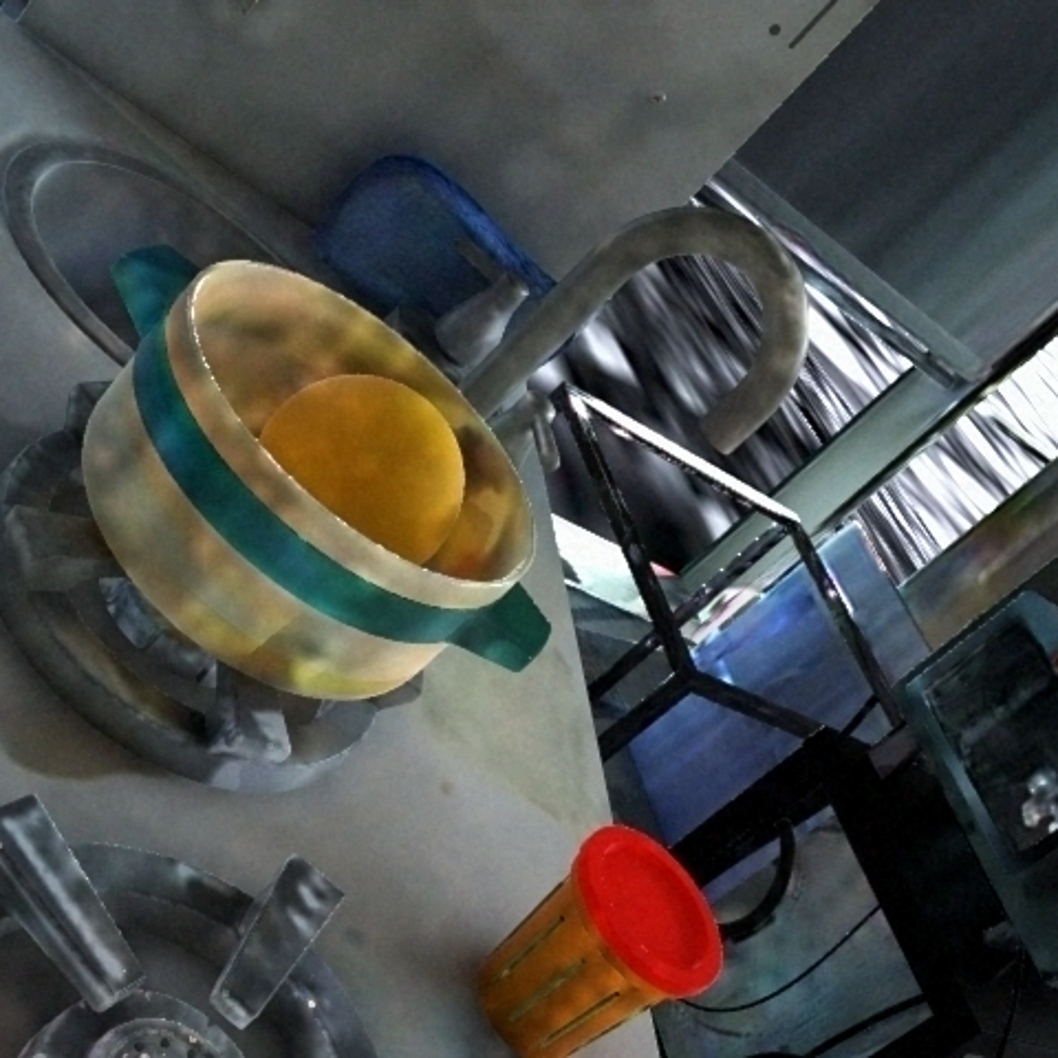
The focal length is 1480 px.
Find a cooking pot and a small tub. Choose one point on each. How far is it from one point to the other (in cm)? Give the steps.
Cooking pot: at (236, 325), depth ~ 44.5 cm
Small tub: at (541, 992), depth ~ 40.3 cm
Difference in the image plane ~ 21.0 cm
Depth difference = 44.5 - 40.3 = 4.2 cm
Distance = sqrt(difference in the image plane**2 + depth difference**2) = sqrt(21.0**2 + 4.2**2) = 21.4 cm
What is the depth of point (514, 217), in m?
0.718
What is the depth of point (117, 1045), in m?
0.306
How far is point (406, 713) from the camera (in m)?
0.489
